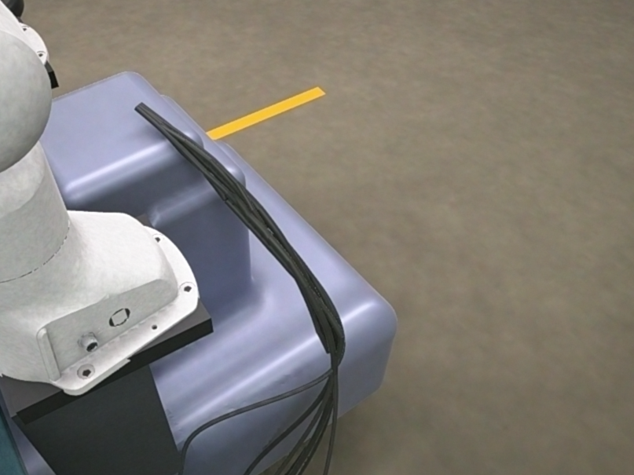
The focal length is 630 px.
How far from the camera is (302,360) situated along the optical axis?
102.6 centimetres

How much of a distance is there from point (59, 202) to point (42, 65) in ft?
0.616

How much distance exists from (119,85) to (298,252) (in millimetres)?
465

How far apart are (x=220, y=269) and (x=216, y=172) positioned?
0.228 m

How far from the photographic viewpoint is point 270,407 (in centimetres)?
100.2

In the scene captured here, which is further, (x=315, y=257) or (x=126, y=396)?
(x=315, y=257)

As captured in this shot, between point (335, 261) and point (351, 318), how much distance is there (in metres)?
0.146

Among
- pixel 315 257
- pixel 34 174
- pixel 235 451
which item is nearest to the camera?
pixel 34 174

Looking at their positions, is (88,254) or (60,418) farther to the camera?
(60,418)

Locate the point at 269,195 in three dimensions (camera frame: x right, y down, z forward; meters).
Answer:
(-0.097, -0.085, 1.290)

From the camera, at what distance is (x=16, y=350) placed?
0.555 m

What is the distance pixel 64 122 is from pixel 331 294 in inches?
21.18

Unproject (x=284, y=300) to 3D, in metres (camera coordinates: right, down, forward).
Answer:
(-0.059, 0.112, 1.120)

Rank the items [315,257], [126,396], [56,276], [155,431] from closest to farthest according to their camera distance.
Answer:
[56,276]
[126,396]
[155,431]
[315,257]

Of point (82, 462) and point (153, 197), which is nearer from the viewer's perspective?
point (82, 462)

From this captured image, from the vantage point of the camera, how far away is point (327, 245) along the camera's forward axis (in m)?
1.222

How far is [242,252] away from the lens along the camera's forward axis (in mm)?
1001

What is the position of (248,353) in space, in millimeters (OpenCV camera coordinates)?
(-115, 195, 1044)

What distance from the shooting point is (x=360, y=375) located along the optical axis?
1.154 meters

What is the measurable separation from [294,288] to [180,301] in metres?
0.502

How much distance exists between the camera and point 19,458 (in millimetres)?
567

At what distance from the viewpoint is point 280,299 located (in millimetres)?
1121

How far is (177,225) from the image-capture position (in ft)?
2.824
